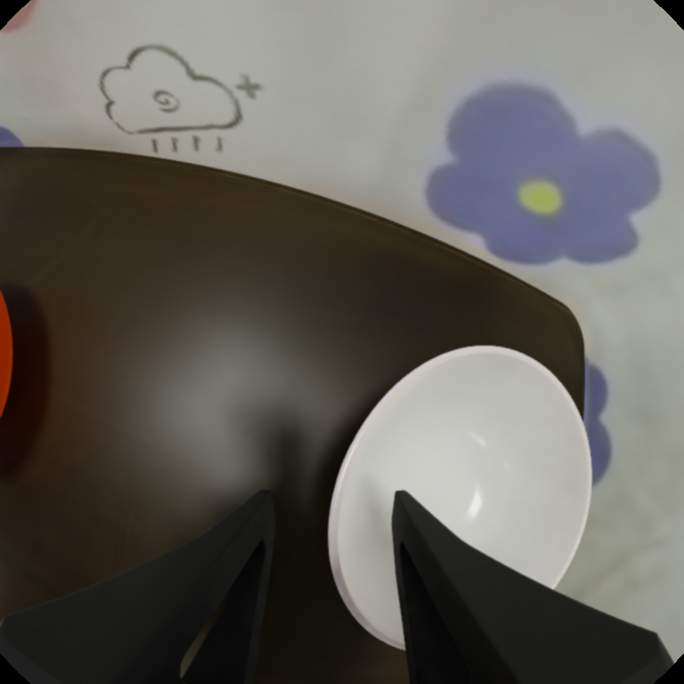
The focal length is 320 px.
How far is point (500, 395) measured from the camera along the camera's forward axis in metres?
0.127

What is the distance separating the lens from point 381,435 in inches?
5.03

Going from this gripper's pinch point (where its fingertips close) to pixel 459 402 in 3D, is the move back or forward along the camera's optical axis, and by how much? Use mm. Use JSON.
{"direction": "forward", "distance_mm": 51}

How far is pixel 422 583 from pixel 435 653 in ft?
0.064

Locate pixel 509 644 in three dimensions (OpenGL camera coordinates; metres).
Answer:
(0.019, -0.035, -0.021)

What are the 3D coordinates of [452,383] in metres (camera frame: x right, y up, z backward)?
(0.045, -0.017, -0.124)

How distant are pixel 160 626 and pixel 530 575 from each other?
0.465 ft

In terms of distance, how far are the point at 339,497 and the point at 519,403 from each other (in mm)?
93

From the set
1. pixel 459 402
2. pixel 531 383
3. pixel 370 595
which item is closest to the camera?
pixel 370 595

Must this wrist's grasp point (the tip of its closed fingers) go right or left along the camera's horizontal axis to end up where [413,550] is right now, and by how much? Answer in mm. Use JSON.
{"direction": "right", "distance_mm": 18}

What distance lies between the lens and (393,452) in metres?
0.135

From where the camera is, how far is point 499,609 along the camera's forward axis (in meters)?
0.028

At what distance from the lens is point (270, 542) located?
0.248 ft

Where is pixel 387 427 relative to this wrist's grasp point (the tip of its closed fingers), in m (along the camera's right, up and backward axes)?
(0.022, 0.012, -0.044)

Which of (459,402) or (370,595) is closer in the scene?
(370,595)

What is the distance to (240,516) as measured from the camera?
0.203ft

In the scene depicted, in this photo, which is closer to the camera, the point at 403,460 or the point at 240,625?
the point at 240,625

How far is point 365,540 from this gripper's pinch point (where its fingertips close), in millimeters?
48

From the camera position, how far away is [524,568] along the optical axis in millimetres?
100

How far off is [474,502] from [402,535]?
9.2 centimetres

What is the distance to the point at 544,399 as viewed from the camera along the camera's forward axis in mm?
114

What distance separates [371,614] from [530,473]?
0.323 ft

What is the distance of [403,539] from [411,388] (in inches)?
2.14

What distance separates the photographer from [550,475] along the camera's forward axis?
0.383ft

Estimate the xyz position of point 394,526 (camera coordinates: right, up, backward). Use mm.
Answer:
(15, -52, -79)

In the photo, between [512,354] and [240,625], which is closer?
[240,625]

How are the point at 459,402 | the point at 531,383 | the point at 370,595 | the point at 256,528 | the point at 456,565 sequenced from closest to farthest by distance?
the point at 456,565
the point at 256,528
the point at 370,595
the point at 531,383
the point at 459,402
